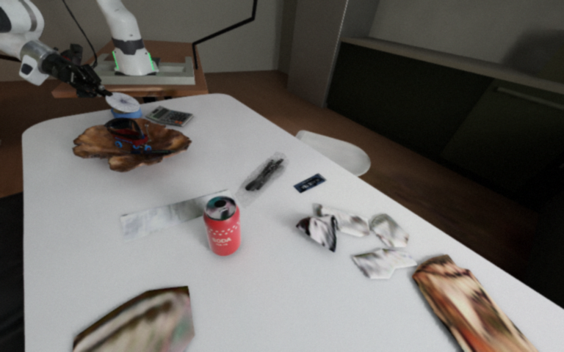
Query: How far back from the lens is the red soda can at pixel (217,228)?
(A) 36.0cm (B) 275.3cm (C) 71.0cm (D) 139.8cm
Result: A
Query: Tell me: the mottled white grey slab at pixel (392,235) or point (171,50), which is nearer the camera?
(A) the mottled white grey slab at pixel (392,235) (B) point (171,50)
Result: A
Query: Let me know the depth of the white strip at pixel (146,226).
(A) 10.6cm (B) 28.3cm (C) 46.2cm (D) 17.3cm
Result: C
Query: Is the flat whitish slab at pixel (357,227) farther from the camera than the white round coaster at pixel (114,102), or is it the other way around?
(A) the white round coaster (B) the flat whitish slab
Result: A
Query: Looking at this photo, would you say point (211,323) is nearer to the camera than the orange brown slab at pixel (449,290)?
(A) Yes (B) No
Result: A
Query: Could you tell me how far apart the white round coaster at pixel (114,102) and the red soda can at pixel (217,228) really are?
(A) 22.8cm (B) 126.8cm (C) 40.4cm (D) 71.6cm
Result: D
